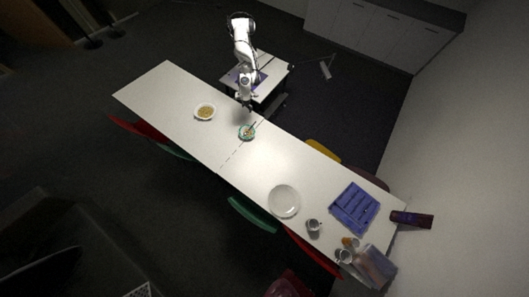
**For my lab report, what is the width of the large white plate near 278,198?**
Approx. 0.26 m

**How far into the scene is the blue tray, counting from the camera?**
Approx. 1.37 m

**the depth at the dark maroon packet?**
Approx. 1.15 m

